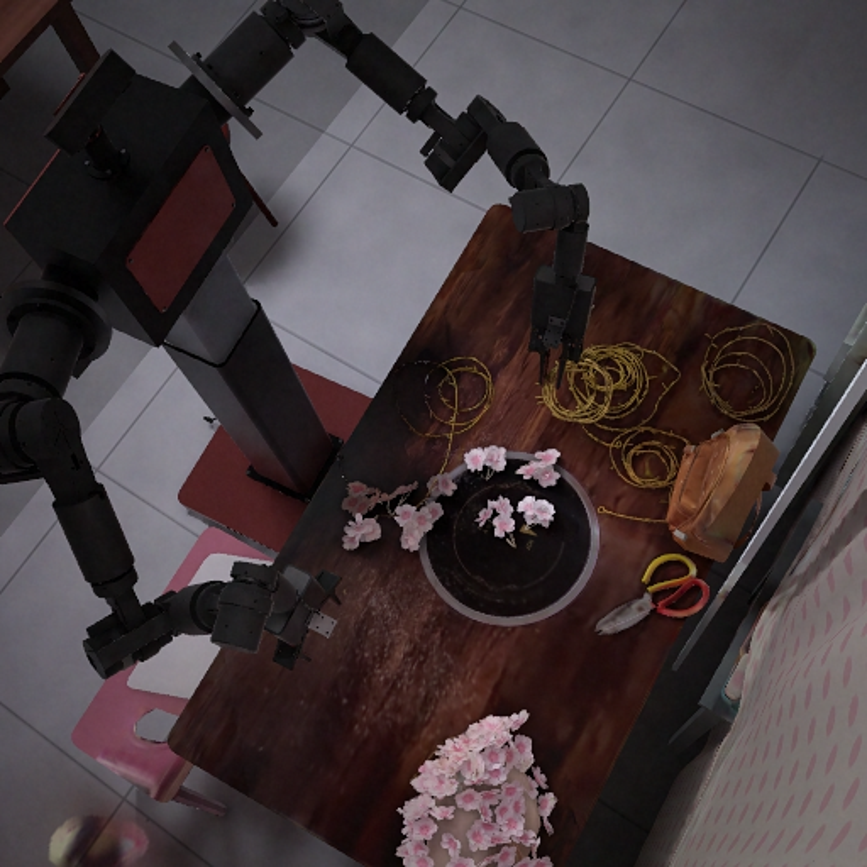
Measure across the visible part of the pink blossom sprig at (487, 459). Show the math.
Real size ~ 7.0 cm
Opposite edges: (470, 470), (504, 450)
Size in pixels = sqrt((504 - 470)**2 + (470 - 450)**2) = 39 px
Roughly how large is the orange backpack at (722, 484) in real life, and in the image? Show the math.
Real size ~ 22.7 cm
Opposite edges: (699, 553), (744, 423)
Size in pixels = sqrt((744 - 699)**2 + (553 - 423)**2) = 138 px
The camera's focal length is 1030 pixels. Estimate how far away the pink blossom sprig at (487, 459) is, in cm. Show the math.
Depth = focal length * real size / size in pixels = 1030 * 7.0 / 39 = 184.9 cm
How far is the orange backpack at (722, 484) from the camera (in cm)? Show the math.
Depth = focal length * real size / size in pixels = 1030 * 22.7 / 138 = 169.4 cm
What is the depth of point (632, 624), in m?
1.724
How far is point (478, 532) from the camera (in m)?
1.816
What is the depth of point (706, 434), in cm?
184.1
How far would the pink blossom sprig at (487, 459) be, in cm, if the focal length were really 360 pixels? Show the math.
Depth = focal length * real size / size in pixels = 360 * 7.0 / 39 = 64.6 cm
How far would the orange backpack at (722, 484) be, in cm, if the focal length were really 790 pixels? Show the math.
Depth = focal length * real size / size in pixels = 790 * 22.7 / 138 = 129.9 cm
